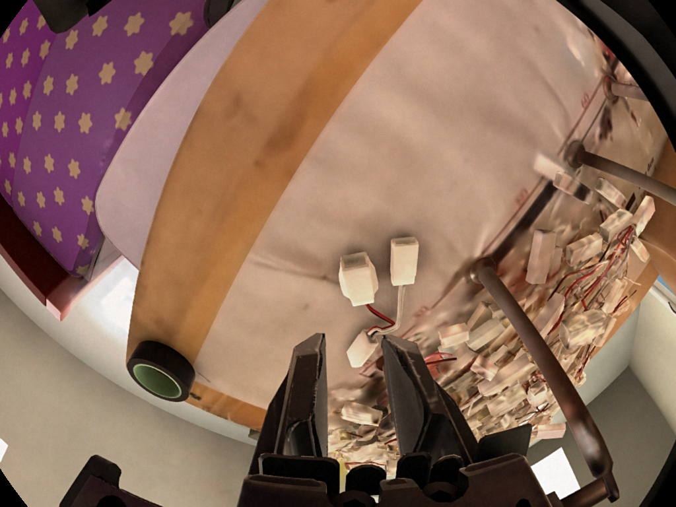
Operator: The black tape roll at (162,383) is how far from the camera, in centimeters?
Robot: ~17 cm.
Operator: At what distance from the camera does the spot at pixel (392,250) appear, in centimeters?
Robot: ~13 cm.
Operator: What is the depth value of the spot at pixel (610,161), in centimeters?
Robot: ~8 cm.
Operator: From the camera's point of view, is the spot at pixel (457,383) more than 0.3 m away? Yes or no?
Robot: No.
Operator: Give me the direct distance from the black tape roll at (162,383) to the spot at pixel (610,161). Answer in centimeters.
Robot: ~33 cm.
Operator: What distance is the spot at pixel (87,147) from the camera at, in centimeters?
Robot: ~39 cm.
